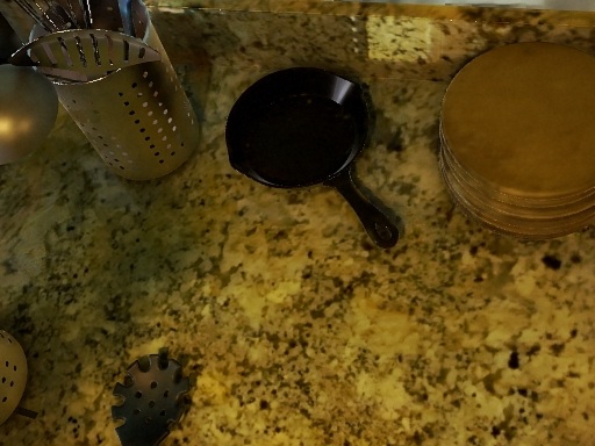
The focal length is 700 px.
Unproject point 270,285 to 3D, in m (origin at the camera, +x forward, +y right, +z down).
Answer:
(0.715, -0.028, 0.063)

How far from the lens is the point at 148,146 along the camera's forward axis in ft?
2.431

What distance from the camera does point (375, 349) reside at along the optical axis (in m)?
0.668

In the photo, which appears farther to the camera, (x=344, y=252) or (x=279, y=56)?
(x=279, y=56)

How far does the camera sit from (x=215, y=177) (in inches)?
30.91

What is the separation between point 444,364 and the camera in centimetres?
65.2

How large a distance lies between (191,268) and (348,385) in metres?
0.206

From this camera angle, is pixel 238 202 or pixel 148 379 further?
pixel 238 202

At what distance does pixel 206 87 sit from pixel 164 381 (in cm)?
35.9

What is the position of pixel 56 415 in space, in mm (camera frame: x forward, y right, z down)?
(687, -236, 188)

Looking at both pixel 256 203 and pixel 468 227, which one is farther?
pixel 256 203

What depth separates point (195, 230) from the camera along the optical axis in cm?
75.8

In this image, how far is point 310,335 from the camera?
0.685 metres

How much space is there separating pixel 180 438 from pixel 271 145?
327mm

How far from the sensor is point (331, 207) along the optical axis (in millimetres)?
745

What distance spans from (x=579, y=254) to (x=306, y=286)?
0.877ft

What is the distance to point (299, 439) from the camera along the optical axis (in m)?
0.641
